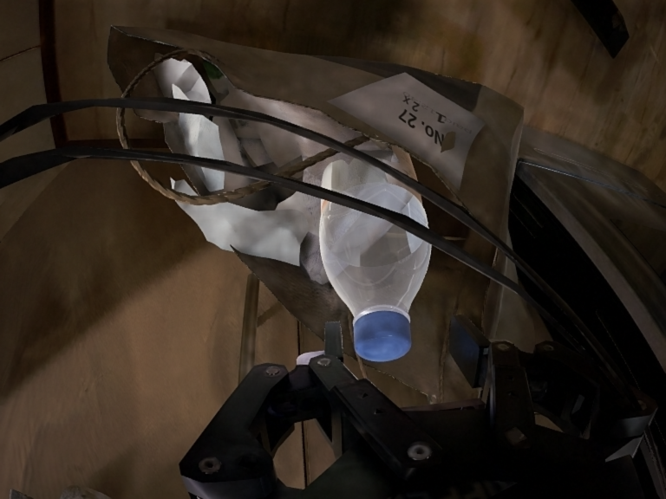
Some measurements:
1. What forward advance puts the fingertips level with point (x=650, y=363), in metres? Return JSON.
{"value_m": 0.028}
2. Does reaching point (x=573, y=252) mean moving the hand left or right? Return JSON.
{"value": "right"}
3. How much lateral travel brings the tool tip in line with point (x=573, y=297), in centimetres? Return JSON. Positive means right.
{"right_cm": 25.7}
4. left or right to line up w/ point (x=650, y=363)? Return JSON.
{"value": "right"}
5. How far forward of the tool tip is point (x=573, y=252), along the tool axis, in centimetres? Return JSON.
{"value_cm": 17.3}
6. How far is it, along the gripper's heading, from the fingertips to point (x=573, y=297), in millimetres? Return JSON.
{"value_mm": 157}
